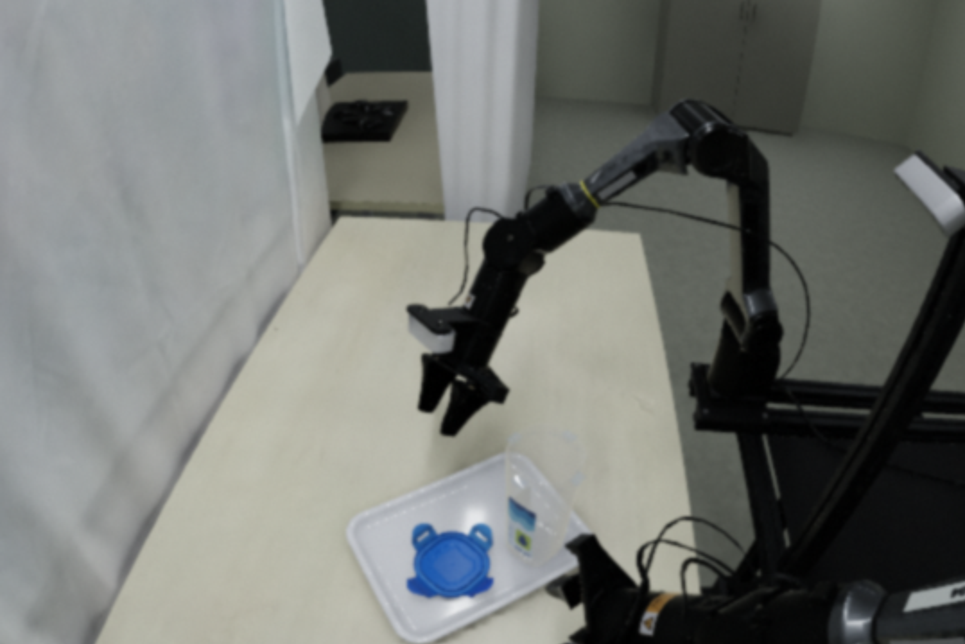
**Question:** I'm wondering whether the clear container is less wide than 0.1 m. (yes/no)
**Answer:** yes

